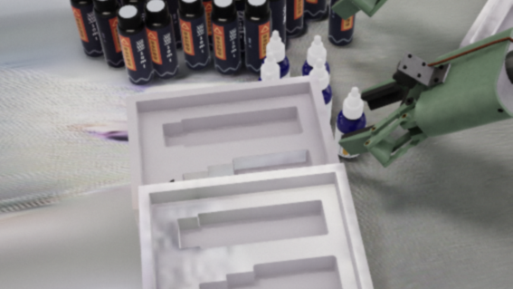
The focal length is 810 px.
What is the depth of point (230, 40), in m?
0.96
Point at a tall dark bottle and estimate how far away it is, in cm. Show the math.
Pixel: (223, 57)
Edge pixels: (212, 43), (239, 41)
Size in pixels = sqrt((239 - 212)**2 + (43 - 41)**2) = 27 px
Physical size ~ 3.2 cm
Depth = focal length * physical size / size in pixels = 810 * 3.2 / 27 = 96.0 cm
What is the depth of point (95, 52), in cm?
103.3
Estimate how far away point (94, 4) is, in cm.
95.0
